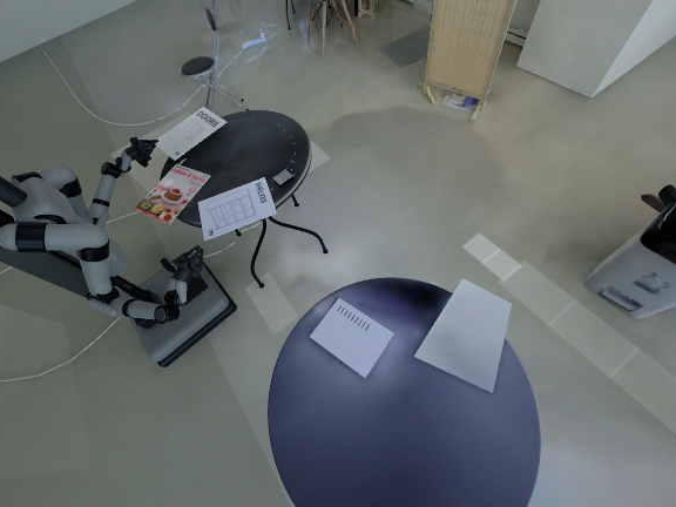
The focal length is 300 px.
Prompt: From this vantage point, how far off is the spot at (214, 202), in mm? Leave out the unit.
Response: 1242

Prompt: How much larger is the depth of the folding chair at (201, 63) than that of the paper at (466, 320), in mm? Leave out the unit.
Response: 1479

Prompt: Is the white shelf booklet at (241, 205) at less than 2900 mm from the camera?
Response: Yep.

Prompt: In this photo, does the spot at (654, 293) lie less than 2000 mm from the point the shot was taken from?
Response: Yep.

